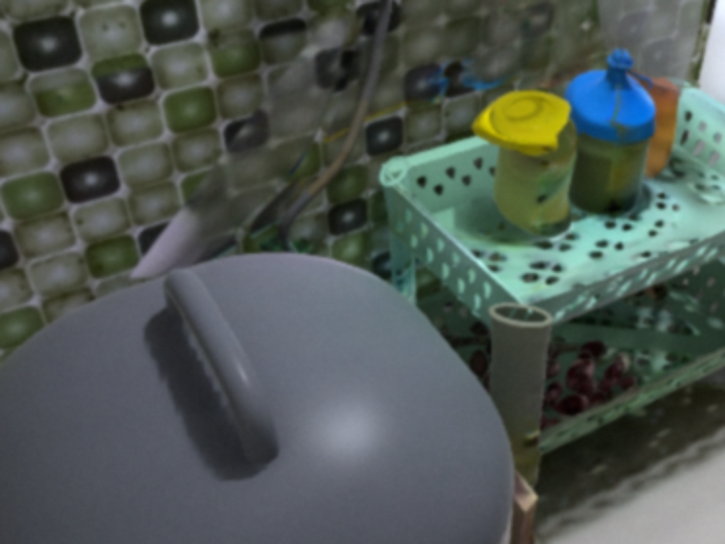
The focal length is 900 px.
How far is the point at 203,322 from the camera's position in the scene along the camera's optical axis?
0.436 meters

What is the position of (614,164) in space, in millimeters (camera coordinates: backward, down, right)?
(-602, -74, 173)

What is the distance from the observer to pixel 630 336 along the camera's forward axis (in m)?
0.723

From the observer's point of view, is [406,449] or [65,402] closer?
[406,449]

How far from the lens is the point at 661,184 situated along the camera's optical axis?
66.5 cm

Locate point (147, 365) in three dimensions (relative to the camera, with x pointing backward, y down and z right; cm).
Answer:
(-46.5, 4.5, -10.3)

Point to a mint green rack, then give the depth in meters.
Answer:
(435,238), 0.584 meters

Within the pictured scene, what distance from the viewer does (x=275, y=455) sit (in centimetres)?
42.0

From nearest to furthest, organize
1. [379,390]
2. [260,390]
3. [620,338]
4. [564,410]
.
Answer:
[260,390] < [379,390] < [564,410] < [620,338]

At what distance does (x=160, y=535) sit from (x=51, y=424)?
0.088 m

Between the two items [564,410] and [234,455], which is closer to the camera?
[234,455]

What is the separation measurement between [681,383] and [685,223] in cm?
13.1

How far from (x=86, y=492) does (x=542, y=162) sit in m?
0.326

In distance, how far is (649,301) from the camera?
754 mm

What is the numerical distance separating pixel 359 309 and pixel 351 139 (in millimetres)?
140

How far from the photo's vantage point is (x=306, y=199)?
0.603 m

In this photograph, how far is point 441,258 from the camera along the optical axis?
586mm

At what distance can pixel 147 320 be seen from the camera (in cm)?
49.4
